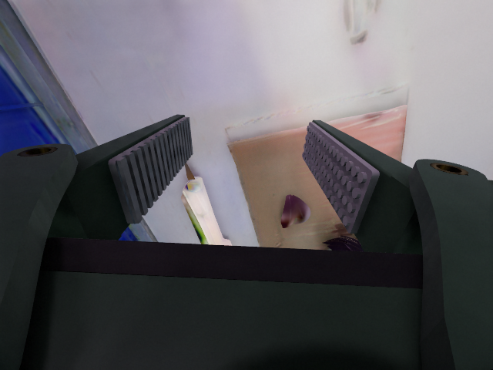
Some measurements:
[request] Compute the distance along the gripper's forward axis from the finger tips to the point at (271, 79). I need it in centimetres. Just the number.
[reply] 9
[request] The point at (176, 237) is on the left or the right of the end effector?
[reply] left
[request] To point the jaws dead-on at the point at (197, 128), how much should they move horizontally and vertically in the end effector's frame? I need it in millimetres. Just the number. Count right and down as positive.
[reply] [-56, 16]
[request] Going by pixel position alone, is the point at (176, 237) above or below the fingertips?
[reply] below
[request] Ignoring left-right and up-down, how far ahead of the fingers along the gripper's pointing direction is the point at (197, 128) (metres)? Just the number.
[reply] 0.09
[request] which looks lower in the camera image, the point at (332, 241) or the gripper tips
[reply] the point at (332, 241)
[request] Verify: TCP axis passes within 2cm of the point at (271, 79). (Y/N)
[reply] N
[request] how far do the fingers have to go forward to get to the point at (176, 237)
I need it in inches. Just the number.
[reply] 4
